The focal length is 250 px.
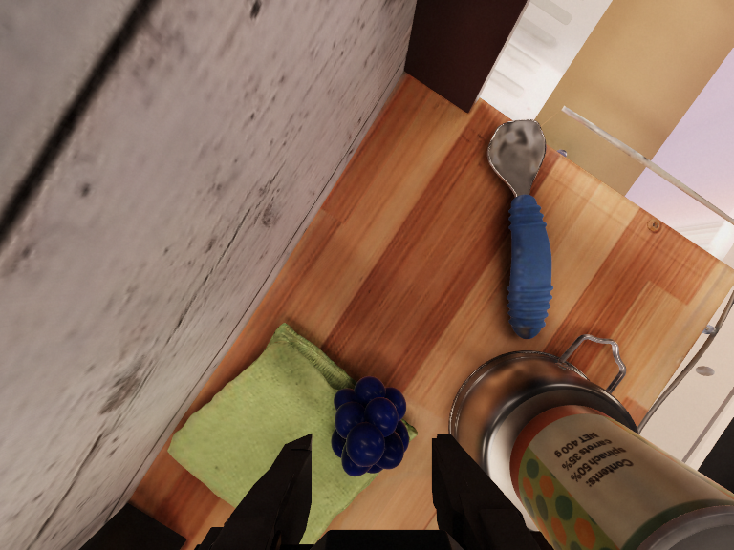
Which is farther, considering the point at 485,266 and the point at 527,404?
the point at 485,266

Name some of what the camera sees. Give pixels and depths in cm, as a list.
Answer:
- spoon [505, 150]: 15.2 cm
- blue grapes [357, 435]: 11.3 cm

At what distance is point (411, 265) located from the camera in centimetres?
15.5

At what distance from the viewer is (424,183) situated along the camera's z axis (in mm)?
155

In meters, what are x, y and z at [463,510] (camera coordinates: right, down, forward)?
(0.028, 0.068, 0.071)

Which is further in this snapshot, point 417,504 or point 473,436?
point 417,504

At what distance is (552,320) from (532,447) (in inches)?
3.03

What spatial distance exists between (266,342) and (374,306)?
0.07 m

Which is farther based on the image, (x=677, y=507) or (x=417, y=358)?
(x=417, y=358)

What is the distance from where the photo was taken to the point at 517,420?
12.6 cm

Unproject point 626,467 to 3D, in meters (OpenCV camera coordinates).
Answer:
(0.092, 0.068, 0.088)

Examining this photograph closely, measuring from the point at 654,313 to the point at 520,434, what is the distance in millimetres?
122

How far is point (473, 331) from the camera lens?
156 mm

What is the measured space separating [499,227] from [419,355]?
95 millimetres

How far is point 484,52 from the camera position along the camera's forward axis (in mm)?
117

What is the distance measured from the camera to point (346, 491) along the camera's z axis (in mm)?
145

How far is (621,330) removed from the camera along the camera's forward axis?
0.511ft

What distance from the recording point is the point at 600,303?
0.16 m
